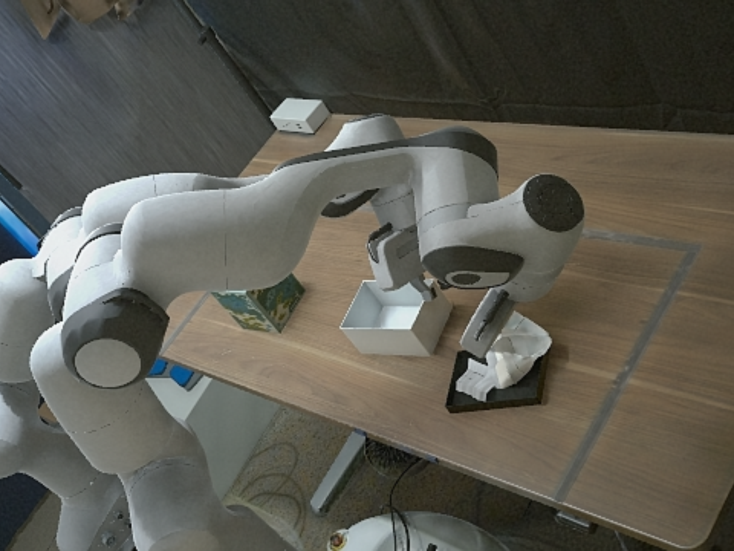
Q: how far between the spot at (269, 475) and the white power outlet box at (305, 118)
In m, please.
A: 1.17m.
Q: how far between the spot at (546, 178) and the white tissue at (528, 345)
In m, please.
A: 0.61m.
Q: how far between the spot at (673, 175) and the spot at (199, 539)
In m, please.
A: 1.03m.
Q: how far between the spot at (369, 297) and the spot at (277, 112)
In m, please.
A: 0.82m.
Q: Need depth of the spot at (269, 475) from the camera. In m, please.
A: 3.11m.
Q: Tell me if the white power outlet box at (305, 118) is nearer to the camera than 1.7m. (Y/N)
A: N.
Q: depth from camera for the white tissue at (528, 345)
In m, please.
A: 1.67m.
